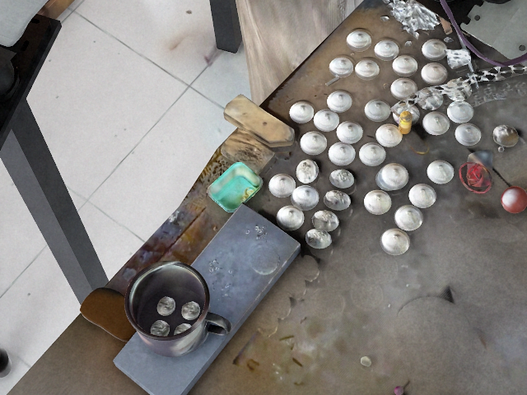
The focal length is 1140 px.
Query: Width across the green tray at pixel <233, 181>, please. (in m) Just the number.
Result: 0.05
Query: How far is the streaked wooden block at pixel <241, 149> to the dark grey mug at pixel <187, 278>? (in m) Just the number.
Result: 0.18
